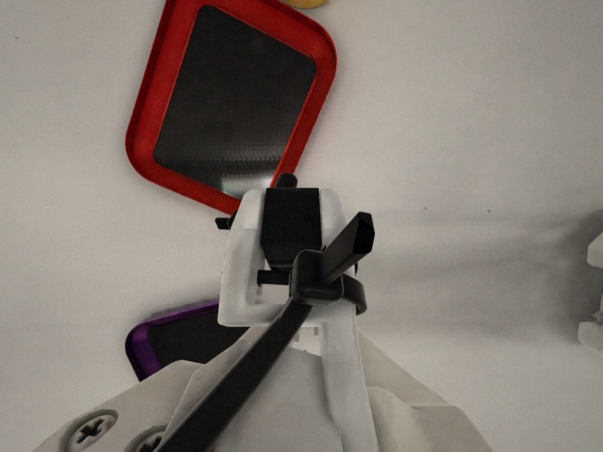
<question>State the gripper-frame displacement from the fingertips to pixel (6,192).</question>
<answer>Left 162 millimeters / up 52 millimeters / forward 26 millimeters.</answer>
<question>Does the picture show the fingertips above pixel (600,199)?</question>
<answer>No.</answer>
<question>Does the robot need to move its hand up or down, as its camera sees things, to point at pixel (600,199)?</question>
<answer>Up.</answer>
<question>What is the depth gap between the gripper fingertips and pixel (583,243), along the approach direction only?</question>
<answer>Around 41 millimeters.</answer>
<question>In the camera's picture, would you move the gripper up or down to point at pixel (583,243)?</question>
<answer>Up.</answer>
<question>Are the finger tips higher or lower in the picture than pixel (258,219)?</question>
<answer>Lower.</answer>
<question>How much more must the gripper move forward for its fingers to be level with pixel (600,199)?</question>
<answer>Around 42 millimeters.</answer>
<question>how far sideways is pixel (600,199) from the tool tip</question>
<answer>Right 209 millimeters.</answer>
